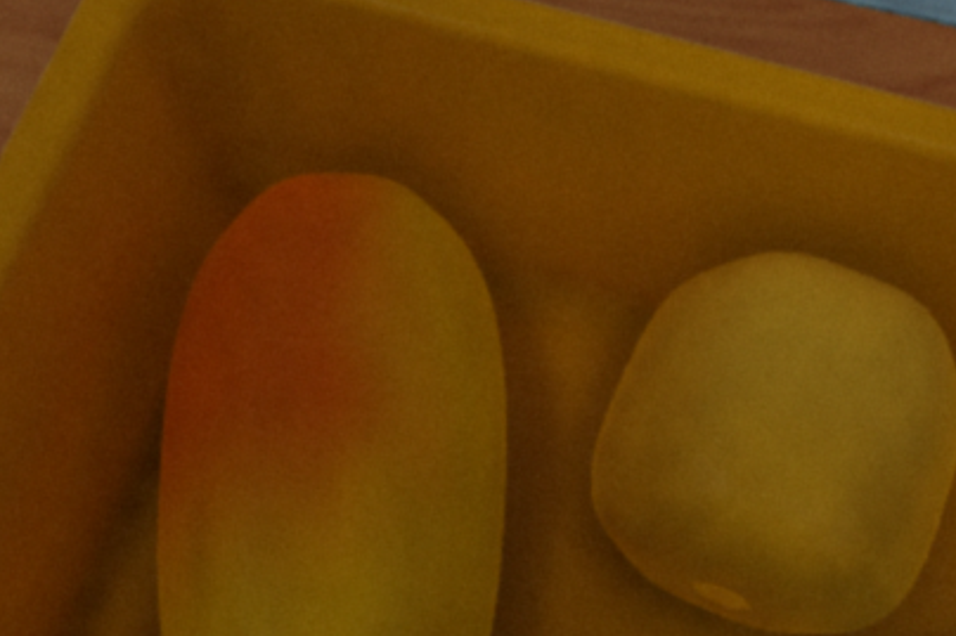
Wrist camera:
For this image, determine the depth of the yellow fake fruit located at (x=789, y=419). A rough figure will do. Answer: Approximately 20 cm.
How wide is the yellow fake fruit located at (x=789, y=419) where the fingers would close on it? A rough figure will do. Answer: Approximately 6 cm.
